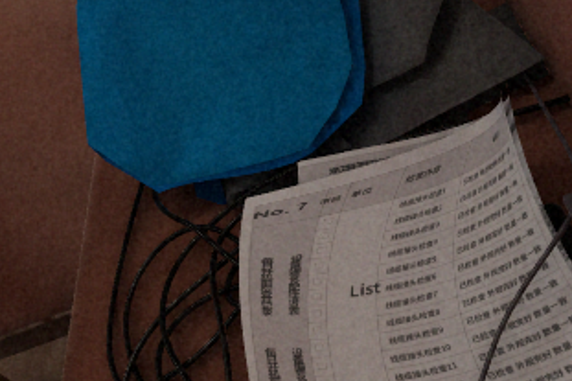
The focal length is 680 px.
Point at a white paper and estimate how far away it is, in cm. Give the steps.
Location: (313, 170)
Edge pixels: (298, 173), (450, 135)
Size in the image = sqrt((450 - 298)^2 + (173 - 135)^2) = 157 px
True size: about 12.3 cm
Distance = focal length * true size / size in the image = 680 * 12.3 / 157 = 53.3 cm
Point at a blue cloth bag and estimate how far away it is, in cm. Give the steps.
Location: (186, 81)
Edge pixels: (84, 109), (362, 42)
Size in the image = sqrt((362 - 84)^2 + (109 - 42)^2) = 286 px
True size: about 30.3 cm
Distance = focal length * true size / size in the image = 680 * 30.3 / 286 = 72.0 cm
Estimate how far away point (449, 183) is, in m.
0.503
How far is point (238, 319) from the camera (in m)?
0.621
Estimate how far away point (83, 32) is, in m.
0.755
